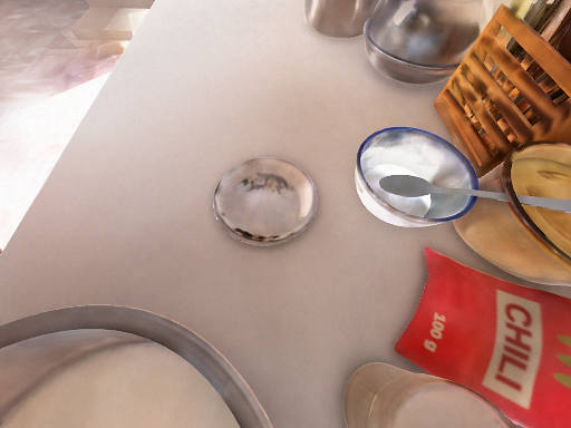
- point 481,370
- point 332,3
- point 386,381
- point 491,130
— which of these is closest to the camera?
point 386,381

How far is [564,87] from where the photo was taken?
0.567ft

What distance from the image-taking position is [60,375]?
150 millimetres

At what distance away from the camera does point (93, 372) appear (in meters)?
0.15

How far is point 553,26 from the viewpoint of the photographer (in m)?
0.19

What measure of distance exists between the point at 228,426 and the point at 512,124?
0.36m

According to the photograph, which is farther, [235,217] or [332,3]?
[332,3]

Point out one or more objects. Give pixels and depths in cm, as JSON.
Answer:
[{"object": "grey spoon", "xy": [392, 183], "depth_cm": 22.0}, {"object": "small saucer", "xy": [259, 213], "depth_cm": 22.7}, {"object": "white bowl", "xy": [444, 164], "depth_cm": 21.2}, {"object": "steel bowl", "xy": [389, 65], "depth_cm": 31.5}]

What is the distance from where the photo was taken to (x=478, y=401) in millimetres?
101

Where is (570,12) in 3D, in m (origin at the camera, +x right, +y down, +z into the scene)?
(0.283, -0.200, 0.210)

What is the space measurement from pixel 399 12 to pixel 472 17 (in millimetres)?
85

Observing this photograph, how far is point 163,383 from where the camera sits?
0.15 metres

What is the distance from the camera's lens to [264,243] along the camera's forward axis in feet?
0.66

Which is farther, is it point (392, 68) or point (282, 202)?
point (392, 68)

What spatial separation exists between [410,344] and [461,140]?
262 millimetres

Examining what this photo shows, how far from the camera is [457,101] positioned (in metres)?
0.28

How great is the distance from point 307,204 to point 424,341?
0.15 metres

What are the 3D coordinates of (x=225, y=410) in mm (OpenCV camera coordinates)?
(-40, 133, 143)
